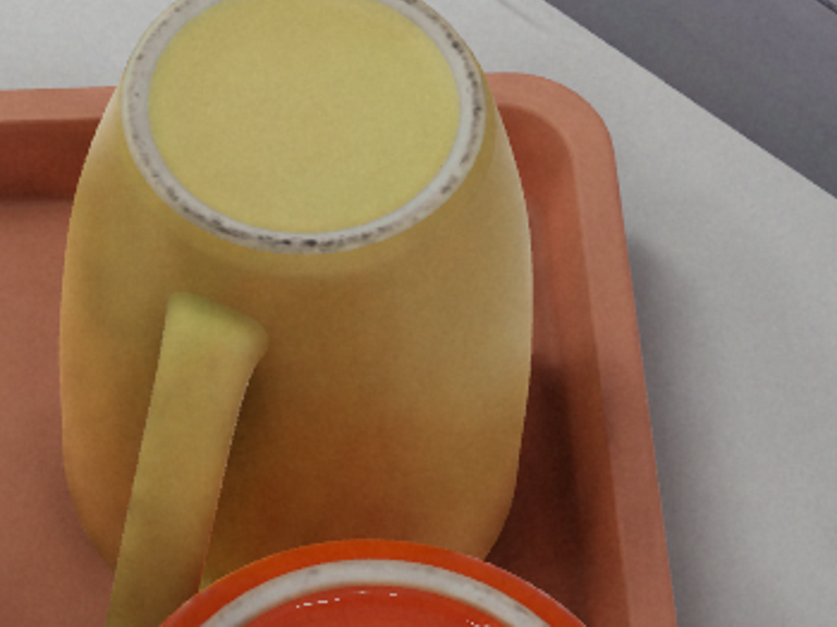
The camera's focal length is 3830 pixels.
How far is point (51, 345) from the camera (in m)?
0.689
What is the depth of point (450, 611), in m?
0.562
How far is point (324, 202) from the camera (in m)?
0.585
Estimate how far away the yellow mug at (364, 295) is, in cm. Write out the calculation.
Real size ~ 7.5 cm
Opposite edges: (62, 295), (532, 295)
Size in pixels = 532 - 62 = 470 px
Depth = focal length * real size / size in pixels = 3830 * 7.5 / 470 = 61.1 cm
